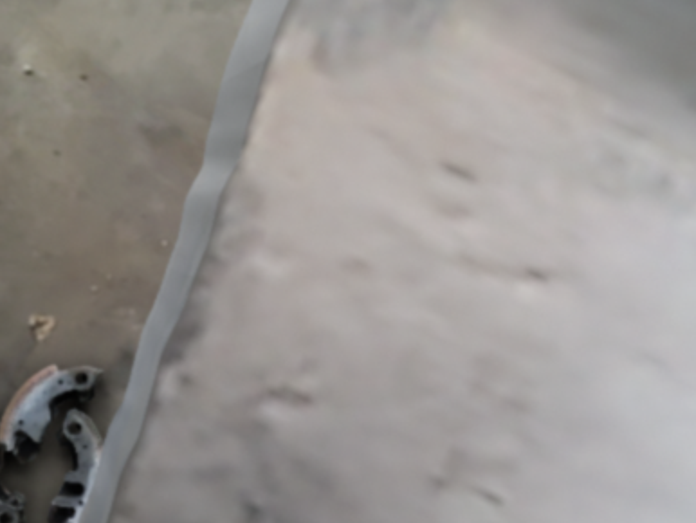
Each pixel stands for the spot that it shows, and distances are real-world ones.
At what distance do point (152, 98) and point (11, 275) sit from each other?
16.8cm

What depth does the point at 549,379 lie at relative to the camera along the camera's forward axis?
0.166 m

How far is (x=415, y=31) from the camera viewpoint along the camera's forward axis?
0.170m

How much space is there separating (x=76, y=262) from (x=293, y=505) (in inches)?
20.25

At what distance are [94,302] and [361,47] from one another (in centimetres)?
50.7

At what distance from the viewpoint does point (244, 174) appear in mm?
164

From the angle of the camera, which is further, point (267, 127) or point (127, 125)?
point (127, 125)

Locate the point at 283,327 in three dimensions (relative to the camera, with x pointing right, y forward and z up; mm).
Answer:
(-12, 162, -12)

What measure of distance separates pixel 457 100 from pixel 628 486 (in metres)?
0.080

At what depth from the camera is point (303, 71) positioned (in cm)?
16.7

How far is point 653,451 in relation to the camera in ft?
0.548

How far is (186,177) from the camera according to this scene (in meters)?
0.647

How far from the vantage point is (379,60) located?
0.169m

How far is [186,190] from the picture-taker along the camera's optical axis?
2.120 ft

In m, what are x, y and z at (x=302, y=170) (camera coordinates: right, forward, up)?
(-0.009, 0.164, 0.017)

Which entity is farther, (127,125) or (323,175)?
(127,125)

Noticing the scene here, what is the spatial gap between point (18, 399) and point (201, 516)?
0.494 m

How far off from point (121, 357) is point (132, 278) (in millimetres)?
59

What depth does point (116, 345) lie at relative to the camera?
2.072 feet

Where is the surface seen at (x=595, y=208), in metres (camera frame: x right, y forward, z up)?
(0.047, 0.170, 0.010)

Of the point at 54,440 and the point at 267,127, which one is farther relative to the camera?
the point at 54,440
